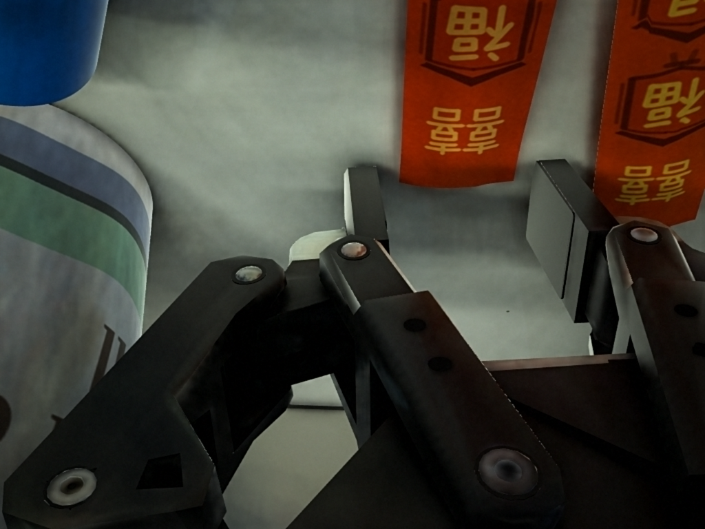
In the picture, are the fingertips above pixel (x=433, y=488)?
Yes.

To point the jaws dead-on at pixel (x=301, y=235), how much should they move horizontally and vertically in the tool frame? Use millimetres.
In the gripper frame, pointing the fingers straight at pixel (x=301, y=235) calls for a shift of 36 millimetres left and 16 millimetres down.

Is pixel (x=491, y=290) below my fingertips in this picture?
Yes.

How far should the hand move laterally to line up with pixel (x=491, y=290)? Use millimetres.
Estimate: 19 millimetres right.

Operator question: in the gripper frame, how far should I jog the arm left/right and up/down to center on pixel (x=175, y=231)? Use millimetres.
The gripper should go 69 millimetres left and 15 millimetres down.

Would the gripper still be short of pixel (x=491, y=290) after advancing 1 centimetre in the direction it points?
Yes

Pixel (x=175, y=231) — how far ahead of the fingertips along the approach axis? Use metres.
Approximately 0.017 metres.

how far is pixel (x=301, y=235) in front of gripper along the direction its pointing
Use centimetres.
1.5 centimetres from the fingertips.

